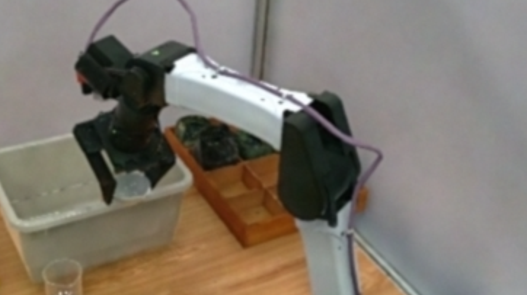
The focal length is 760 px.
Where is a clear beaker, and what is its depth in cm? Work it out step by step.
Location: (61, 294)
Edges: (45, 287), (81, 286)
Size in the image = sqrt((81 - 45)^2 + (287 - 286)^2) = 36 px
Actual size ≈ 5.1 cm
Distance = focal length * actual size / size in the image = 760 * 5.1 / 36 = 107.7 cm
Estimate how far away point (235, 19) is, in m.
1.60
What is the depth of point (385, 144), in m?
1.38
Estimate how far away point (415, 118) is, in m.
1.29
